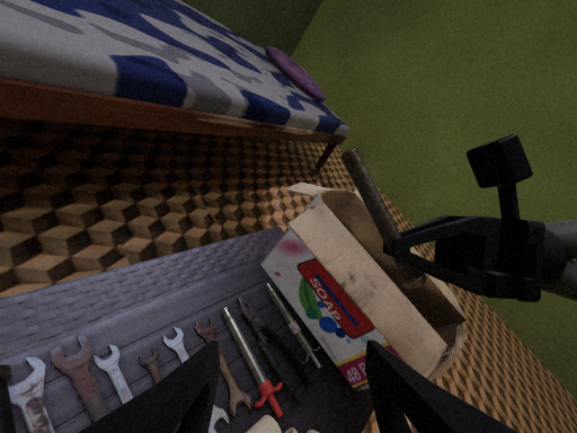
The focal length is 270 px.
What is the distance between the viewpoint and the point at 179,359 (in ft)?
1.231

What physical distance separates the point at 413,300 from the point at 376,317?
178mm

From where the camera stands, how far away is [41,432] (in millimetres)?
265

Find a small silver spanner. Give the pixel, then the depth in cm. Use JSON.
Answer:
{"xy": [107, 365], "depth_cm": 32.7}

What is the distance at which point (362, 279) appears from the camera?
1.365 ft

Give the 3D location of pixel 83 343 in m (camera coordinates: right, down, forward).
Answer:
(-0.250, 0.155, 0.328)

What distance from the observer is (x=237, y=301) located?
48.9 cm

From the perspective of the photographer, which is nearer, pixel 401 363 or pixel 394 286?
pixel 401 363

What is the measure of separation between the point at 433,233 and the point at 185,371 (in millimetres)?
226

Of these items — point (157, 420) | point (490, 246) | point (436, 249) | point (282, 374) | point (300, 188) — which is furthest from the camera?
point (300, 188)

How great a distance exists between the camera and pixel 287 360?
0.469 m

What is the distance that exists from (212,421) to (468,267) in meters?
0.356

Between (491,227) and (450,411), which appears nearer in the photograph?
(450,411)

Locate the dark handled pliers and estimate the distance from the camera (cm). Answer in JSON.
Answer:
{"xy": [243, 306], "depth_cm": 48.1}

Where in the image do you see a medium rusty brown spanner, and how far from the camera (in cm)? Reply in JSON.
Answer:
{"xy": [237, 394], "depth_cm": 38.5}

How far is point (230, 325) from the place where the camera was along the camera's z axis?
0.442m

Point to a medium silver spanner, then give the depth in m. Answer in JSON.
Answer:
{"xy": [180, 352], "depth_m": 0.381}

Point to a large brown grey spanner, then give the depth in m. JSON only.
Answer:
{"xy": [95, 397], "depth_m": 0.303}

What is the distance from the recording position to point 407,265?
24.7 centimetres

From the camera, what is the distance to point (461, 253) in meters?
0.239

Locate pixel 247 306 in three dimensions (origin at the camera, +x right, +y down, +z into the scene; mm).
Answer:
(-74, 162, 485)

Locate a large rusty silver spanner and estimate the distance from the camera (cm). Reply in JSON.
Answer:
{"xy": [33, 404], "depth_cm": 27.4}

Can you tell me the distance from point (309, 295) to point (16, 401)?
402 mm
